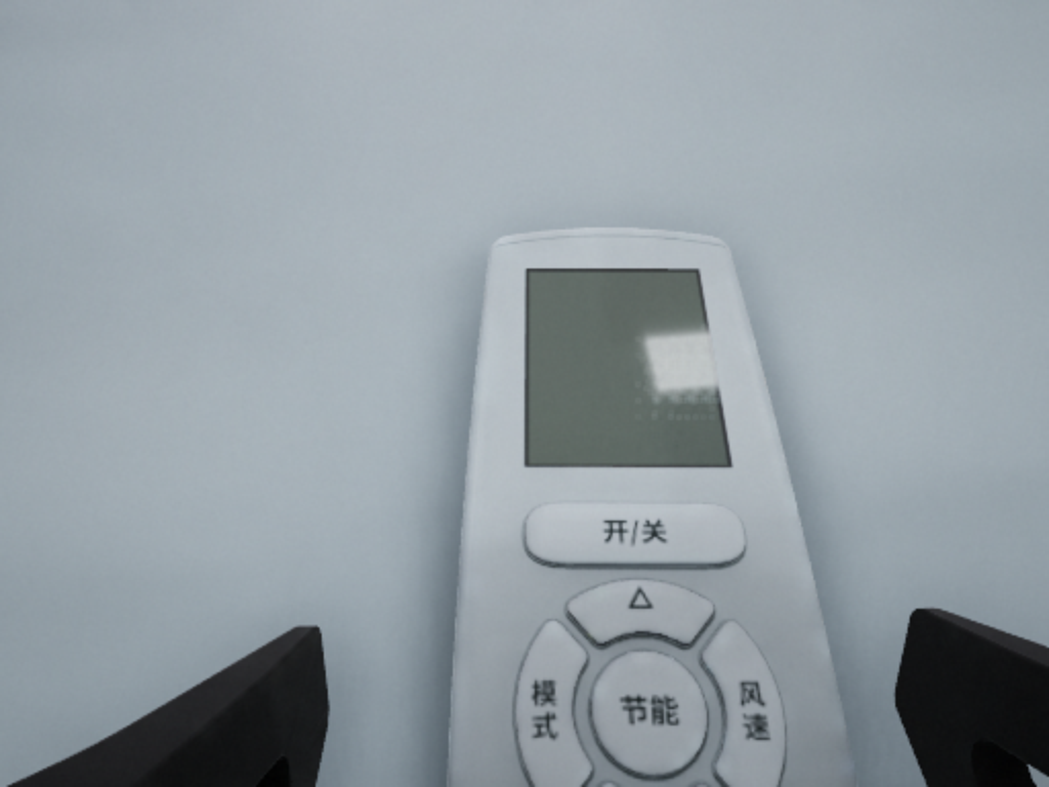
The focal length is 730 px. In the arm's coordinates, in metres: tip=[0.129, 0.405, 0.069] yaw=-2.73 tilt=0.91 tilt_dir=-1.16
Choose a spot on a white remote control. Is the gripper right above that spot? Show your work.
White remote control: pixel (582, 578)
Spot straight below the gripper: (605, 674)
Gap right in the picture ≈ -0.002 m
Gap up in the picture ≈ 0.013 m
Picture right, in the arm's axes = (cos(yaw), sin(yaw)) = (cos(-2.73), sin(-2.73)) = (-0.916, -0.400)
Picture up, in the arm's axes = (-sin(yaw), cos(yaw)) = (0.400, -0.916)
Move = gap right × picture right + gap up × picture up = -0.002 × (-0.916, -0.400) + 0.013 × (0.400, -0.916) = (0.007, -0.011) m
Target = tip + move = (0.129, 0.405) + (0.007, -0.011) = (0.136, 0.394) m
Distance to move = √(0.007² + (-0.011)²) = 0.013 m
Lined up (within 0.02 m)? 0.013 < 0.02, so yes
